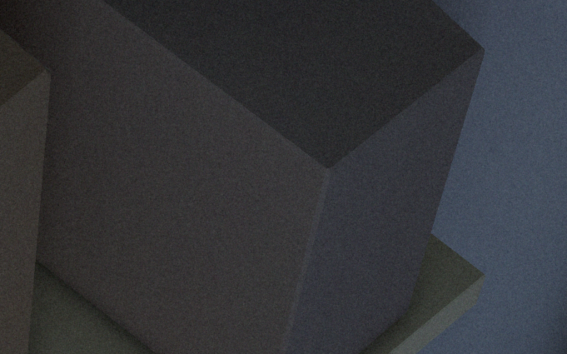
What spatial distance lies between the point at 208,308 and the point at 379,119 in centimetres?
15.3

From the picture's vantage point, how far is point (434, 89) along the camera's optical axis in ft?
4.291

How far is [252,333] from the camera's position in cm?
136.7

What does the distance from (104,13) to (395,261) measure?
0.694 feet

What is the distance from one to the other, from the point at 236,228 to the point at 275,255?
0.024 m

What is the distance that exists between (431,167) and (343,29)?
9.3 cm

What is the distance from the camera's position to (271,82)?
128.9 centimetres

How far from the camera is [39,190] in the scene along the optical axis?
1306mm

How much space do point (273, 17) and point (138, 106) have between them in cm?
7.7

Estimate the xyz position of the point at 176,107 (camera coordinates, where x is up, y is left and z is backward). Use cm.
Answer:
(3.2, 5.0, -130.9)

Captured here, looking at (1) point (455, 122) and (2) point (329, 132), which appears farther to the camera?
(1) point (455, 122)

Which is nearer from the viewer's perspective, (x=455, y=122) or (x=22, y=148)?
(x=22, y=148)

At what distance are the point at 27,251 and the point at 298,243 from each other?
131 mm

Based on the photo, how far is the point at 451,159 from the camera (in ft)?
4.553

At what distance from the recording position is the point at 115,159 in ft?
4.480

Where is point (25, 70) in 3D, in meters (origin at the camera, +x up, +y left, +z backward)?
(0.047, 0.115, -1.249)

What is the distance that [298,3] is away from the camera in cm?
132.5

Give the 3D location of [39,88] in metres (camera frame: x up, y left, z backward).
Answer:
(0.039, 0.108, -1.249)

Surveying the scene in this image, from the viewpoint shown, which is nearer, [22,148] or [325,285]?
[22,148]

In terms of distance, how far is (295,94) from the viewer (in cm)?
128.7

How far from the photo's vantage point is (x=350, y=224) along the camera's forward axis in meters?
1.324
